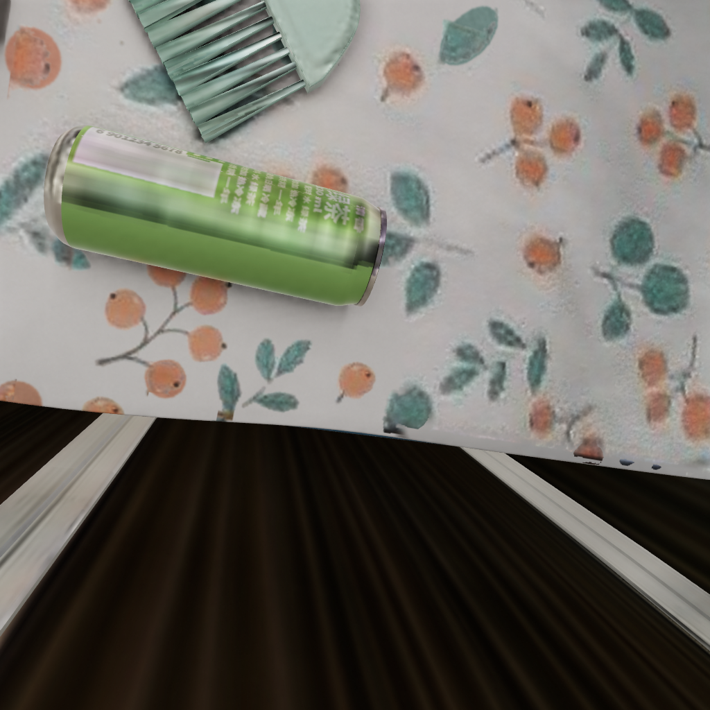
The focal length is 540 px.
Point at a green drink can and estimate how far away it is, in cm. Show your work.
Position in the image: (146, 193)
Edge pixels: (45, 176), (379, 265)
Apparent size = √((379 - 45)² + (265 - 176)²) = 346 px
Actual size ≈ 15.0 cm
Depth = focal length · actual size / apparent size = 540 · 15.0 / 346 = 23.4 cm
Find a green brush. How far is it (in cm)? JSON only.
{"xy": [321, 38], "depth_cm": 28.2}
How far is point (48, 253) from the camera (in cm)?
28.3
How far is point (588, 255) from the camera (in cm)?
34.1
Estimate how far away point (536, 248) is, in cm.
33.4
